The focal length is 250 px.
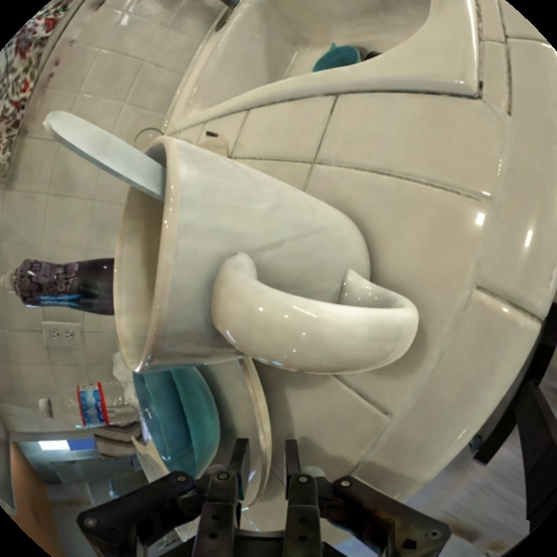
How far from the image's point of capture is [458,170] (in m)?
0.086

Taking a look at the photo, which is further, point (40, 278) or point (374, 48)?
point (374, 48)

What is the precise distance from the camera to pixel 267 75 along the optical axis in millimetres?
422

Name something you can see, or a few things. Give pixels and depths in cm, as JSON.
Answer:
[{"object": "white spoon", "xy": [98, 146], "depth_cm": 3.6}, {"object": "white mug", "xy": [285, 280], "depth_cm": 7.3}, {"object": "clear water bottle", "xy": [73, 399], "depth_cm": 22.1}, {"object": "purple dish soap bottle", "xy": [45, 285], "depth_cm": 19.6}]

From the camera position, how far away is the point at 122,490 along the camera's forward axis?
1019mm

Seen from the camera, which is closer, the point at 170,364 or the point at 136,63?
the point at 170,364

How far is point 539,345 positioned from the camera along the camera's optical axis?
0.460 m

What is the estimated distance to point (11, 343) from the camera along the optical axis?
34.5 centimetres

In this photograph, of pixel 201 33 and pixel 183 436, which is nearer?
pixel 183 436

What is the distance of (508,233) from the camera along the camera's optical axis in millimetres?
70

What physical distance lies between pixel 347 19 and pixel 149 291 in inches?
23.95

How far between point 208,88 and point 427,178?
1.557 feet

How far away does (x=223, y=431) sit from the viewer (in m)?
0.195

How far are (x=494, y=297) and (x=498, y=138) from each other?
0.074 m

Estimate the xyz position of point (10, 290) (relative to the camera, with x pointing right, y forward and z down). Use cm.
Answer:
(-32.5, 17.3, 1.5)

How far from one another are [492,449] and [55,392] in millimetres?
1464

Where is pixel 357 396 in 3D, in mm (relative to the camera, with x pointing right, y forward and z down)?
(42, 118, 63)

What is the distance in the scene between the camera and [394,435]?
0.098 meters
